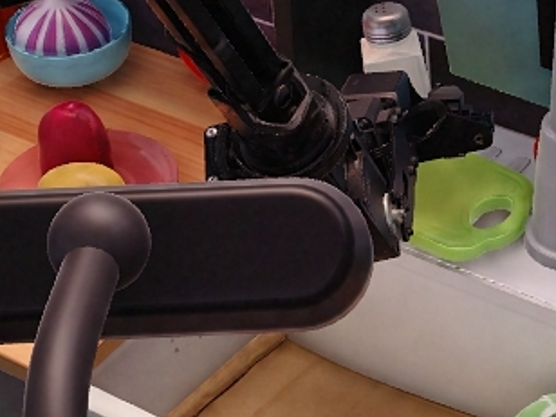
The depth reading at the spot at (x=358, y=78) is 80 cm.
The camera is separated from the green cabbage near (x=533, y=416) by 82 cm.
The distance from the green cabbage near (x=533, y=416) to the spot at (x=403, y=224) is 16 cm.
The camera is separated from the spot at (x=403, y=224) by 71 cm.
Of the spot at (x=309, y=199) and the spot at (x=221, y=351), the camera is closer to the spot at (x=309, y=199).
